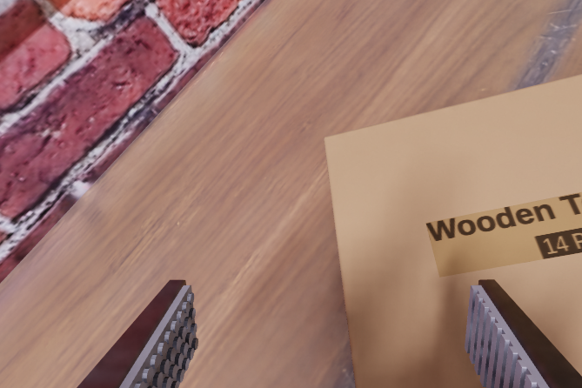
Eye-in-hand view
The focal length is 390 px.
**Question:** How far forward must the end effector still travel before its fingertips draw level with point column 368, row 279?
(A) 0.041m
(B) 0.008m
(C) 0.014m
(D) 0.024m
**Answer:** (A) 0.041m

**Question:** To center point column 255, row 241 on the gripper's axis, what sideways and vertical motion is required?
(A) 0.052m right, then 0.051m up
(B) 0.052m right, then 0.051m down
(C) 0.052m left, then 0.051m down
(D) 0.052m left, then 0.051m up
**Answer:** (C) 0.052m left, then 0.051m down

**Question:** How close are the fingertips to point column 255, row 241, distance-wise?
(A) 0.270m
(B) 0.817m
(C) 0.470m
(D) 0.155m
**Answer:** (D) 0.155m

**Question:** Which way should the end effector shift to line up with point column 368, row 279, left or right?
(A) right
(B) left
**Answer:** (A) right

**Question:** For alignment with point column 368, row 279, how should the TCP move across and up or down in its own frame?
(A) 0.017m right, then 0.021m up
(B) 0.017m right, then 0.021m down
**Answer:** (B) 0.017m right, then 0.021m down

